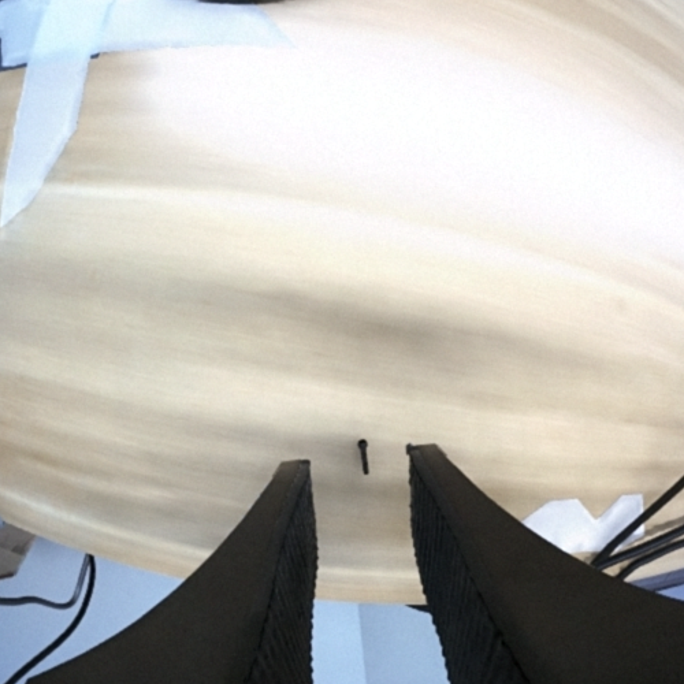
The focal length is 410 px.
Find the distance between point 15,233 and the camera. Report lengths in centimeters.
about 10.6cm
What's the camera's distance to point 71,557 in centimeters?
about 90.5cm
In this picture, how far from the camera is point 484,60 in centimeters?
about 9.6cm
please estimate depth for point 662,282
Report lengths in centimeters.
about 11.6cm
Tell me the distance from the viewpoint to point 363,129. Report lengths in centimeters.
about 10.2cm
Depth estimate for point 627,66, please. Report lengths in centimeters.
about 9.3cm
how far away is point 463,69 from point 363,129
Report lengths in centimeters.
about 3.6cm
